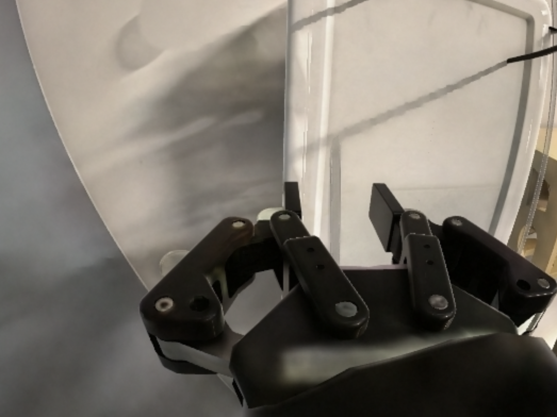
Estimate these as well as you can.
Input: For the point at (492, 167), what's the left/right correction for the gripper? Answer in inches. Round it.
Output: 5 inches right to line up with the point at (492, 167).
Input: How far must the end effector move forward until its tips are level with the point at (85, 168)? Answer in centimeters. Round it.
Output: Close to 16 centimeters.
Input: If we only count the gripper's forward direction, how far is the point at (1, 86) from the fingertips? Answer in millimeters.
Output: Still 94 millimeters.
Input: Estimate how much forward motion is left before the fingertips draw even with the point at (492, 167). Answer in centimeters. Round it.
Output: Looks like 4 centimeters.
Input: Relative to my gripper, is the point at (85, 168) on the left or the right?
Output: That's left.
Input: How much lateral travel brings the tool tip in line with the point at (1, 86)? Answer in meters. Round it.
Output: It comes to 0.33 meters left.
